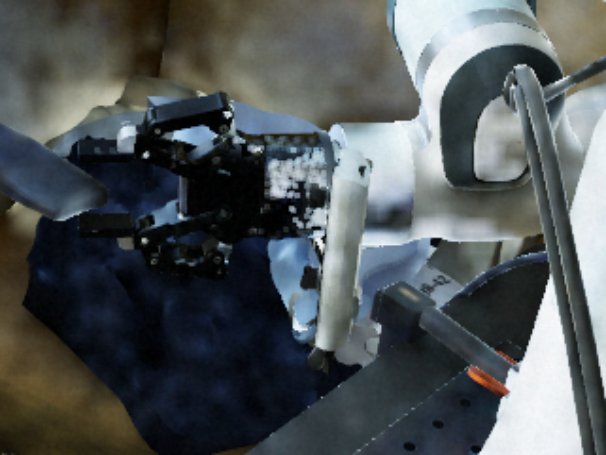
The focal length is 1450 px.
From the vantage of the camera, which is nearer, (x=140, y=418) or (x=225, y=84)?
(x=140, y=418)

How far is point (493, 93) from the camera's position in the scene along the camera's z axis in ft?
3.089

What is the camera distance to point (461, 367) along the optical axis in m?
0.827

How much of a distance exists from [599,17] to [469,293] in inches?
25.07

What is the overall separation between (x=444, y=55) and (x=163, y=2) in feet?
2.314

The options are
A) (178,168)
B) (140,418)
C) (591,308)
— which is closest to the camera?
(591,308)

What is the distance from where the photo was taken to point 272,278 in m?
1.205

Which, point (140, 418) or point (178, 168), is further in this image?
point (140, 418)

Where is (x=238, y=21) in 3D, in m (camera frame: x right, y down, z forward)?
(-0.070, -0.223, 1.569)

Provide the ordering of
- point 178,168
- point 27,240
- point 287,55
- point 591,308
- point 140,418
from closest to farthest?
point 591,308 < point 178,168 < point 140,418 < point 27,240 < point 287,55

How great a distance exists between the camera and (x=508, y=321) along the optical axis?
2.848ft

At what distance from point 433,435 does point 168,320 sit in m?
0.486

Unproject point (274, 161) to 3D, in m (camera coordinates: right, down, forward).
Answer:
(-0.019, -0.045, 0.990)

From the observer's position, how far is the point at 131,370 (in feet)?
3.935

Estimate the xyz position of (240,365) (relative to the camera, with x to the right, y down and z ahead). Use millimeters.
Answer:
(-51, 114, 1191)

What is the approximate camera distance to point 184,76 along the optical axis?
5.404 ft

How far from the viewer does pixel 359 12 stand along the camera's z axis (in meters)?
1.503

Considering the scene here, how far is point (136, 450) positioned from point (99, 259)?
0.540 ft

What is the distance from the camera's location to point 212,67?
1614 mm

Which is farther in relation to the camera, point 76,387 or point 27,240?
point 27,240

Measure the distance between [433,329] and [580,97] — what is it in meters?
0.506

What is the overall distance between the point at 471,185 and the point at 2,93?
0.562 meters

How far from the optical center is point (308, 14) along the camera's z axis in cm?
152.6
